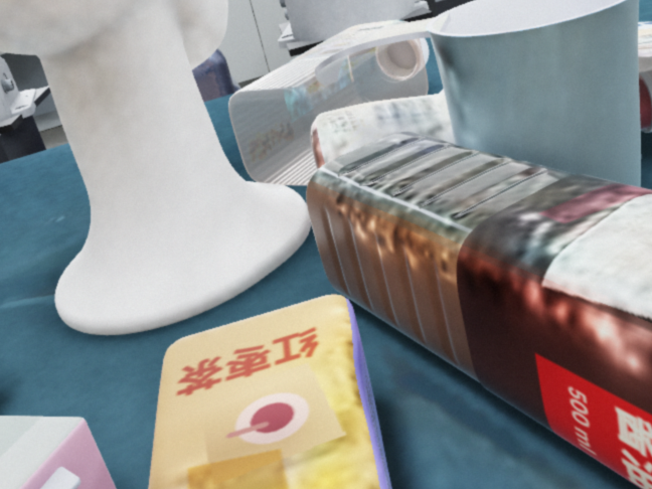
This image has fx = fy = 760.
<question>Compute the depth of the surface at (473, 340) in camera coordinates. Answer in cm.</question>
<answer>~24.0 cm</answer>
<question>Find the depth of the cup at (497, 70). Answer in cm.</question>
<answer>~27.3 cm</answer>
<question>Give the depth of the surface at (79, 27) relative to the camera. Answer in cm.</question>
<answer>~34.8 cm</answer>
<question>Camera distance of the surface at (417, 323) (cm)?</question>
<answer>~27.3 cm</answer>
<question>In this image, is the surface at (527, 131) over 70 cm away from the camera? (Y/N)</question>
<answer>N</answer>
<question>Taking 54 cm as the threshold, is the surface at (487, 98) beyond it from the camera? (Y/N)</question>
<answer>N</answer>
